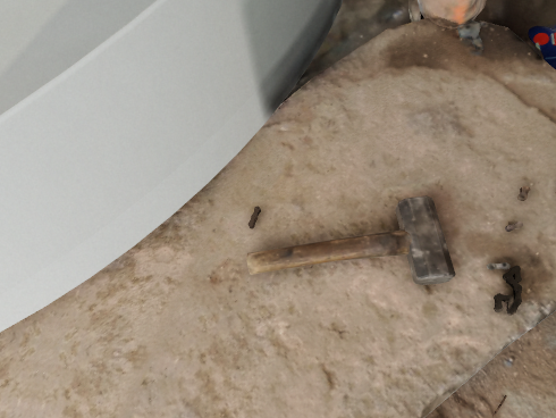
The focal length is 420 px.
(1) Is the sledge hammer located at <419, 244> in excess of 1000 mm from the lens?
A. Yes
B. No
Solution: B. No
(2) The point at <245, 377> or the point at <269, 234>: which one is nearer the camera?
A. the point at <245, 377>
B. the point at <269, 234>
Solution: A. the point at <245, 377>
(3) Which lies at the greater depth: the point at <419, 348> or the point at <120, 278>?
A. the point at <419, 348>
B. the point at <120, 278>
Solution: B. the point at <120, 278>
(4) The point at <419, 348> and the sledge hammer located at <419, 244>: distance?
A. 218 mm
B. 122 mm
C. 38 mm
D. 68 mm
Solution: B. 122 mm
(5) What depth does the camera see the point at <336, 352> at?
A. 508 mm
B. 853 mm
C. 302 mm
Solution: A. 508 mm
(6) I want to know how far the point at <209, 43> is from the camera.
A. 1010 mm
B. 111 mm
C. 232 mm
D. 484 mm
Solution: D. 484 mm
(7) Estimate, in the real 3D scene, the distance from the point at <336, 352> to the point at <269, 234>.
A. 286 mm
B. 180 mm
Solution: B. 180 mm
